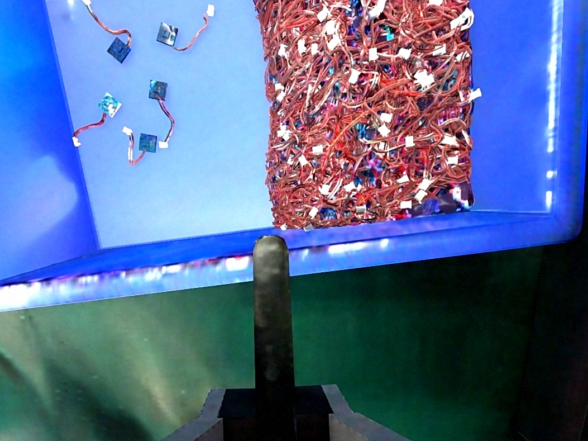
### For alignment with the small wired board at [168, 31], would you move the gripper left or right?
left

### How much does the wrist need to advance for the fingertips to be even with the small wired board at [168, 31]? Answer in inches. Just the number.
2

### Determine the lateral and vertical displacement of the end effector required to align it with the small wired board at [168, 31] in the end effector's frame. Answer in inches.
2 left and 7 up

